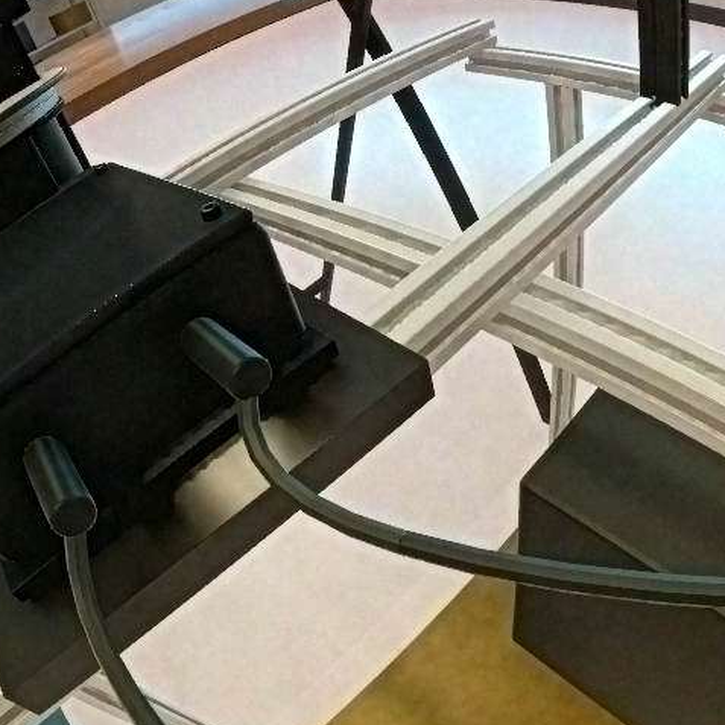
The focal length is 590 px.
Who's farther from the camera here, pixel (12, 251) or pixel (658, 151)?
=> pixel (658, 151)
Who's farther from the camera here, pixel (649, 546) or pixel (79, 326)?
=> pixel (649, 546)
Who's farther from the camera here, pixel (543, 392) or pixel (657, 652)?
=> pixel (543, 392)
